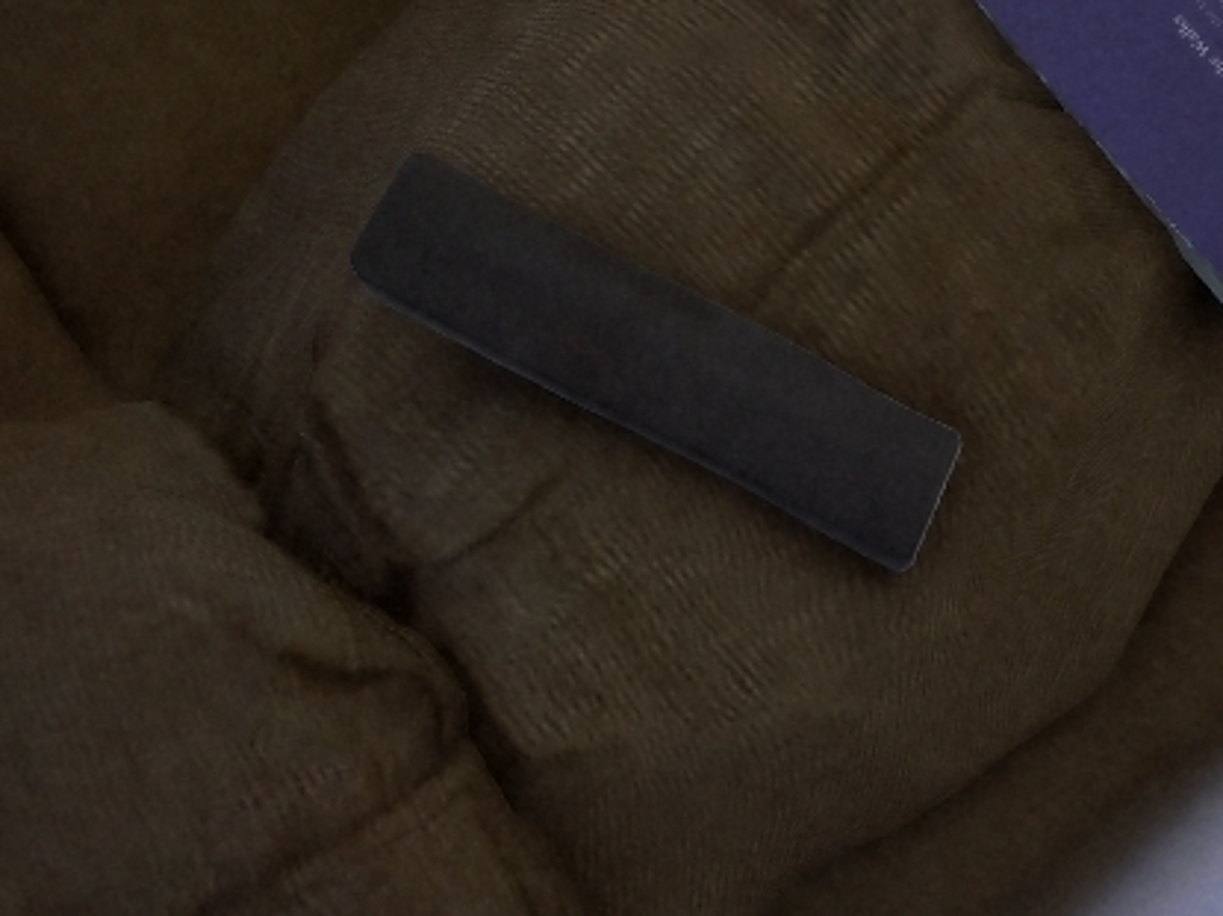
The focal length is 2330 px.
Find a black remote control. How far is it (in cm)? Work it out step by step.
Position in the image: (635, 343)
Opposite edges: (374, 211), (936, 505)
Span in the image = sqrt((936 - 374)**2 + (505 - 211)**2) = 634 px
Real span ~ 17.8 cm
Distance from the camera = focal length * real span / span in the image = 2330 * 17.8 / 634 = 65.4 cm
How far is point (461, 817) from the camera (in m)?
0.618
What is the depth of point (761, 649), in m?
0.642
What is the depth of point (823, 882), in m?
0.675
